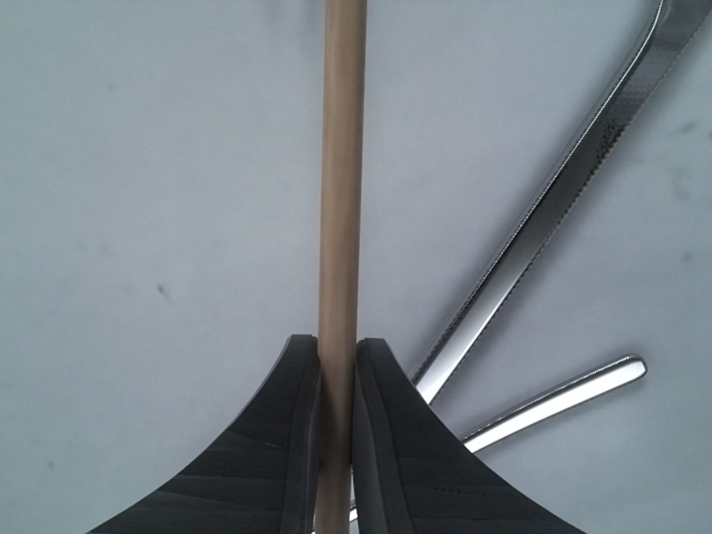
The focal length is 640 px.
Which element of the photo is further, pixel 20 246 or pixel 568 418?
pixel 568 418

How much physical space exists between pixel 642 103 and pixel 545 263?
0.046m

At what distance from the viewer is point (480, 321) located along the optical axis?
171mm

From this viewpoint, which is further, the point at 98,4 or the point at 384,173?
the point at 384,173

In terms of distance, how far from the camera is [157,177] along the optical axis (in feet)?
0.502

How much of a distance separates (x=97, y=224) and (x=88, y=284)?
0.69 inches

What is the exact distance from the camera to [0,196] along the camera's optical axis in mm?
152

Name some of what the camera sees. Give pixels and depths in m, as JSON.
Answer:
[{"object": "wooden chopstick", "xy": [340, 258], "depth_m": 0.103}, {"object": "metal knife", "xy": [512, 254], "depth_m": 0.163}]

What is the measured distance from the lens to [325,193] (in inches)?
3.92

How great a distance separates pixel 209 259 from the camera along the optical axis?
164 millimetres

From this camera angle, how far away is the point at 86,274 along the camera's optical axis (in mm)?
163

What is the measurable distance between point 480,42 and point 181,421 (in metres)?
0.131

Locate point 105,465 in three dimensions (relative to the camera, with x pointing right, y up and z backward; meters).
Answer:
(-0.076, -0.060, -0.191)

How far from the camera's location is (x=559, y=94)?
151 millimetres

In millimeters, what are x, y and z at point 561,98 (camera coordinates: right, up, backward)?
(48, 40, -152)

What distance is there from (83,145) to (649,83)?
13.1 centimetres

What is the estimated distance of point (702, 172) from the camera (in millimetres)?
163

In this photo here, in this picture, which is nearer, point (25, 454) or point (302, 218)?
point (302, 218)
